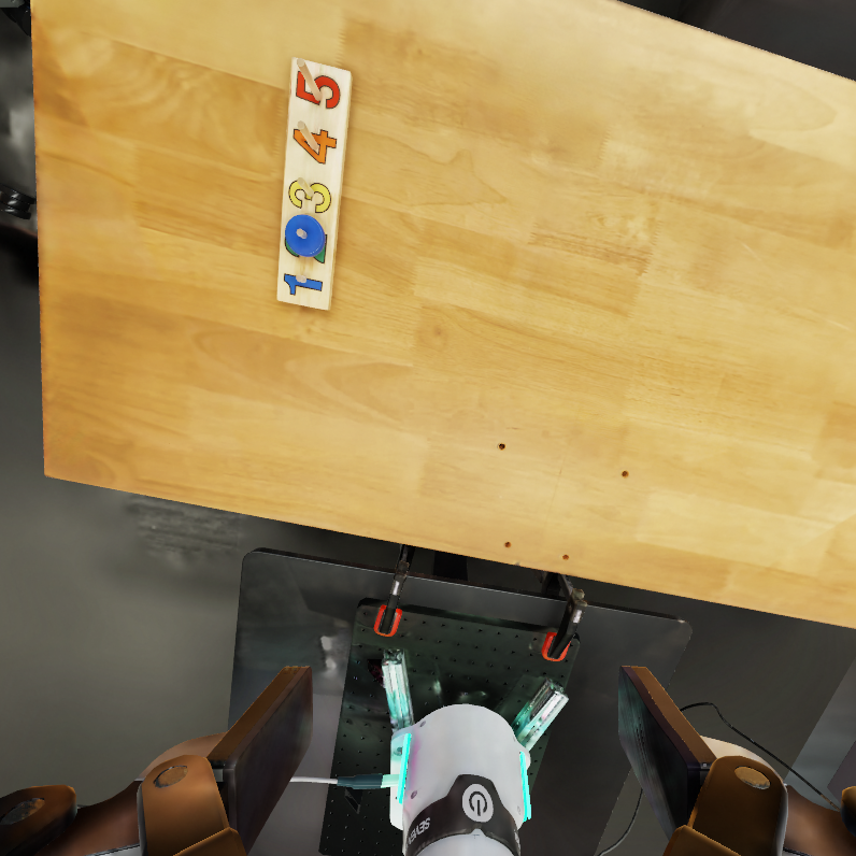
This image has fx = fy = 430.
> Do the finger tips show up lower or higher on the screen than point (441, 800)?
higher
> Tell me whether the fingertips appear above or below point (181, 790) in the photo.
above
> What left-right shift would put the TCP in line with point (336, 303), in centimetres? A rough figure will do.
left by 15 cm
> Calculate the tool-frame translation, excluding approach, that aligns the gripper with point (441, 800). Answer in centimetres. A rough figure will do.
left by 3 cm, down by 30 cm
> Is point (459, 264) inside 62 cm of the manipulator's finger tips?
yes
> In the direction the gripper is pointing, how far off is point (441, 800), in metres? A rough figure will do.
approximately 0.31 m
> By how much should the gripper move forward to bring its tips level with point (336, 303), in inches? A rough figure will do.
approximately 13 in
